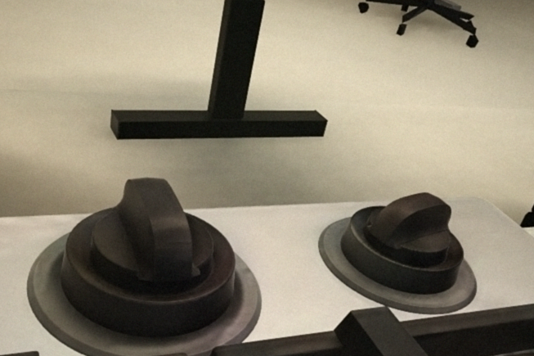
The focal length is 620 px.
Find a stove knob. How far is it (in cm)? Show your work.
Position in the image: (428, 264)
Endpoints: (389, 203), (414, 293)
Span in pixels = sqrt((414 - 389)^2 + (293 - 203)^2) = 93 px
Actual span: about 2.7 cm
Depth = focal length * actual span / span in pixels = 620 * 2.7 / 93 = 18.0 cm
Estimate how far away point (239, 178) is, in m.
1.487
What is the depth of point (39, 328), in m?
0.143
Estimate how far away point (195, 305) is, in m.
0.144
